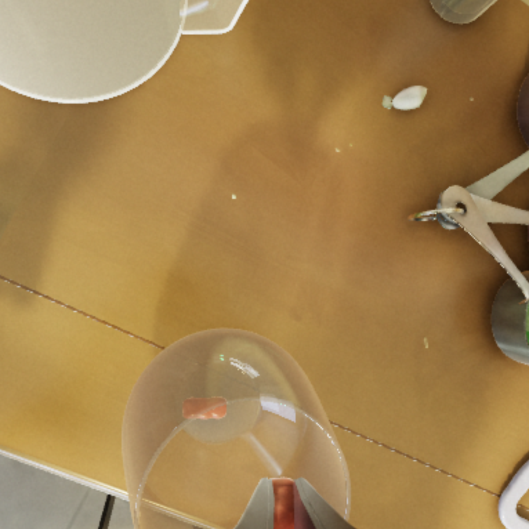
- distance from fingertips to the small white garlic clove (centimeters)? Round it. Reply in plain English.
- My estimate: 24 cm.
